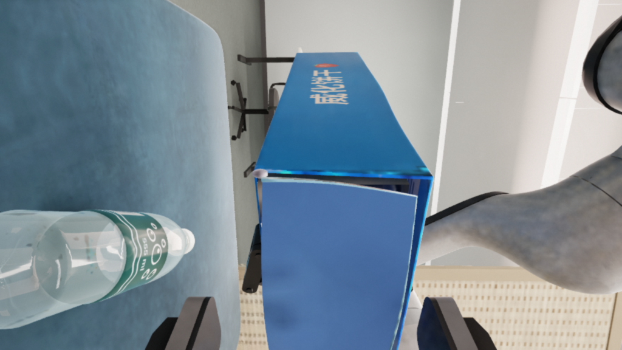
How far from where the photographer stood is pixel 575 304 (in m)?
0.827

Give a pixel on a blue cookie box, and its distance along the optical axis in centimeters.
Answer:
(341, 124), 12.1 centimeters

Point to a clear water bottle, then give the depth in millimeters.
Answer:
(110,259), 207 millimeters

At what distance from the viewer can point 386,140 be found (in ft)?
0.353

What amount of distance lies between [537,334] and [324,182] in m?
1.038

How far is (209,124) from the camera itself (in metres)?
0.586

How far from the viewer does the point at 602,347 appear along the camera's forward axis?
846mm

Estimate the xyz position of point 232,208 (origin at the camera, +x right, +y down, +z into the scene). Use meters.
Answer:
(-0.177, 0.076, 0.744)

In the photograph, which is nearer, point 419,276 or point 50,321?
point 50,321

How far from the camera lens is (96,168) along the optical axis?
0.287 metres

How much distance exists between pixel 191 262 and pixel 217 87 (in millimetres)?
326

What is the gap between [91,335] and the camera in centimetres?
28.1

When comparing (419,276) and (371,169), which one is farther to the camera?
(419,276)

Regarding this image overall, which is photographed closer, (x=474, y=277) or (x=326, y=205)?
(x=326, y=205)

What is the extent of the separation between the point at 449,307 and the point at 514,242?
0.979 ft

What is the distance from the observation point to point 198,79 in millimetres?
532

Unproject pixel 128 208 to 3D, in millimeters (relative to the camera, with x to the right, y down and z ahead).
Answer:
(-186, 34, 335)

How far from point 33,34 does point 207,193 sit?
0.373 metres

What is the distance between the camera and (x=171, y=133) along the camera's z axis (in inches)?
17.06
